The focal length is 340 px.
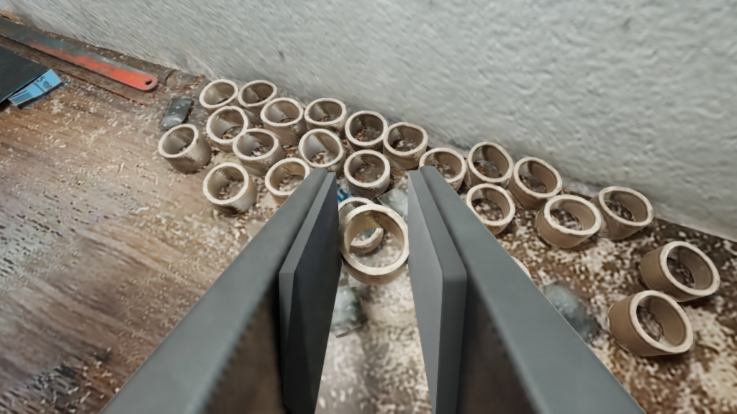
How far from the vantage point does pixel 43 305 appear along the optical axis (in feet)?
0.464

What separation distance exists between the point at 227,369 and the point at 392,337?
10.8cm

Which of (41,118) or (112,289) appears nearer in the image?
(112,289)

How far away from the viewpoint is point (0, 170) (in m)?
0.174

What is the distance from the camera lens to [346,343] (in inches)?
5.09

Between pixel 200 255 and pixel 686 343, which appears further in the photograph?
pixel 200 255

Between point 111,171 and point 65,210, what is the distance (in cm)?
2.6

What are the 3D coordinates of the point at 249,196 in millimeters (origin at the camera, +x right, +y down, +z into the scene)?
(-53, -5, 152)

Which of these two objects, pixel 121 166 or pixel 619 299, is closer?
pixel 619 299

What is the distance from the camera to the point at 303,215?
0.062 metres

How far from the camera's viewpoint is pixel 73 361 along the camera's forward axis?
0.131 metres

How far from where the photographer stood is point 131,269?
147mm

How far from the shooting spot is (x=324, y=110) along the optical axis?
0.575 feet

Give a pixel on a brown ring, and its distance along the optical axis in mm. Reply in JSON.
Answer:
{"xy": [356, 217], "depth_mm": 97}

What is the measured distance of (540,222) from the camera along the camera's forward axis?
0.141 m

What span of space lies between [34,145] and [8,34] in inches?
4.08

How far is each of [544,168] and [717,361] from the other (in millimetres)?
90

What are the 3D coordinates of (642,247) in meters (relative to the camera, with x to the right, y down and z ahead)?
(0.113, 0.017, 0.141)
